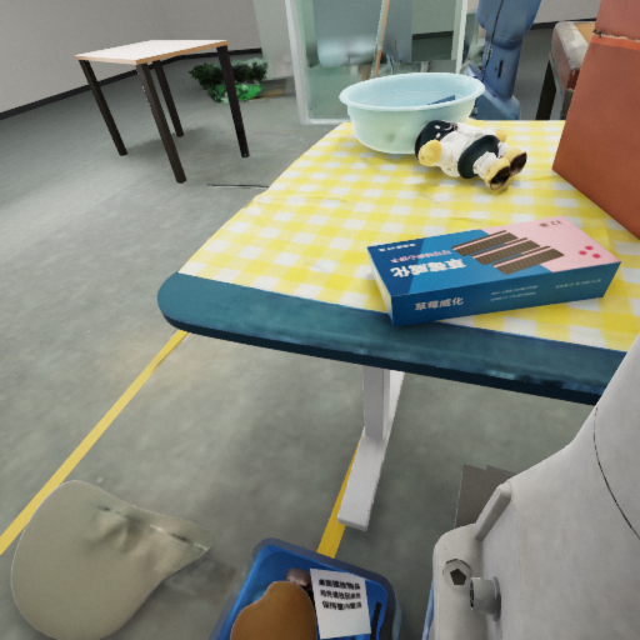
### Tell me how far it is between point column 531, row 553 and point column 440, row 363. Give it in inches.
I'd say 8.1 inches.

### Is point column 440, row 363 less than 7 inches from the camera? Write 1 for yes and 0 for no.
0

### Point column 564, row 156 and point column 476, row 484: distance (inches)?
I get 21.4 inches.

